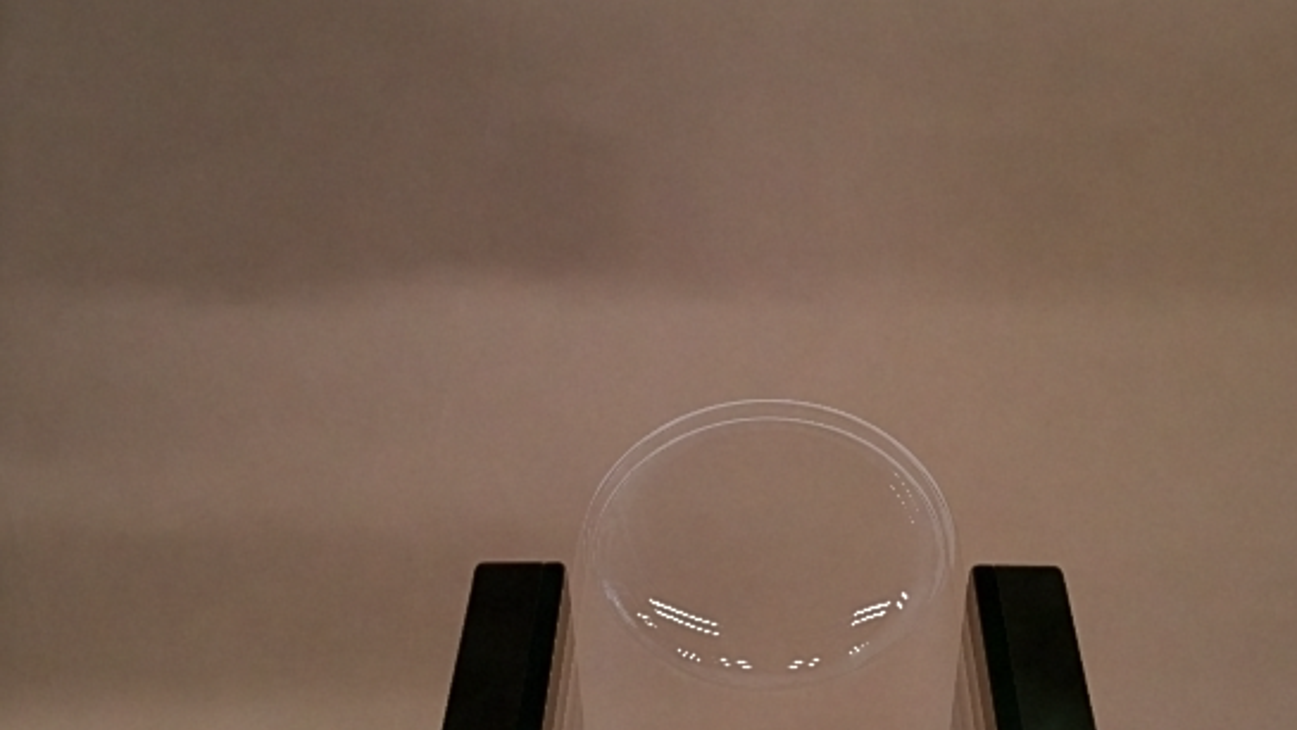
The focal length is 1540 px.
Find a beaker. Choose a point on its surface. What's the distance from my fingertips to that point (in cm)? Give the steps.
Where the fingertips would meet: pixel (767, 648), depth: about 12.8 cm
Beaker: pixel (767, 548), depth: about 11.3 cm
Ahead = object depth - fingertip depth = 11.3 - 12.8 = -1.5 cm
Right of the fingertips: about 0.0 cm
Down from the fingertips: about -0.9 cm
Distance = sqrt(ahead^2 + right^2 + down^2) = sqrt((-1.5)^2 + 0.0^2 + (-0.9)^2) = 1.7 cm
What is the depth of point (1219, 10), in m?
0.154
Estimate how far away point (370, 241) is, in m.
0.168
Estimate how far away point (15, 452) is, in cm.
18.5
